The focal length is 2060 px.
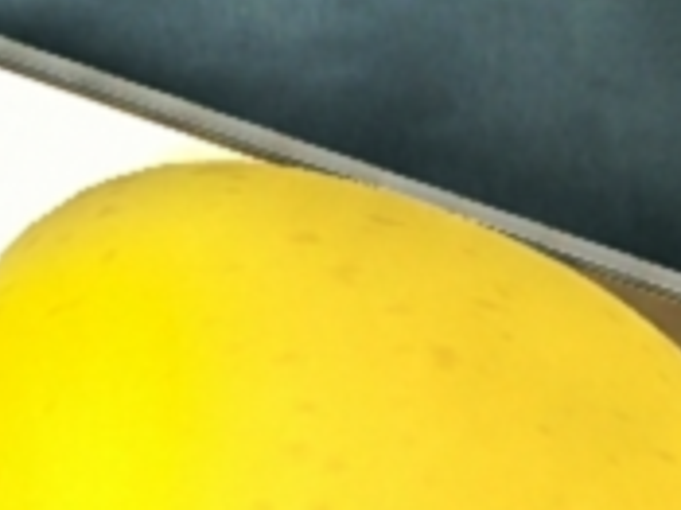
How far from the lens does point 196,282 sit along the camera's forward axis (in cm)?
14.5

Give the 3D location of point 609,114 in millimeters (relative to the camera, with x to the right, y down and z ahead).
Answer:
(27, -14, 208)

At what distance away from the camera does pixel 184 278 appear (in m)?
0.145

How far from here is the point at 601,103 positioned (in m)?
0.208

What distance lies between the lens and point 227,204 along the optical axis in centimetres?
15.3

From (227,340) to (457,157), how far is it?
2.90 inches

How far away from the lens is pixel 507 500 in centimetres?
13.2

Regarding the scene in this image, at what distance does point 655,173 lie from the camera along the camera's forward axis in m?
0.209

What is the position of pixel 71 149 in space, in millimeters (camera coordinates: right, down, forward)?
(-25, -10, 190)

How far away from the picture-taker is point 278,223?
0.151 m

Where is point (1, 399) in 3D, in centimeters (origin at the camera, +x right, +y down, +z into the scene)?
(-2.3, 1.0, 14.1)

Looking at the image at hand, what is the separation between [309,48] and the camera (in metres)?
0.207

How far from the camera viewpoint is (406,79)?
20.7 centimetres
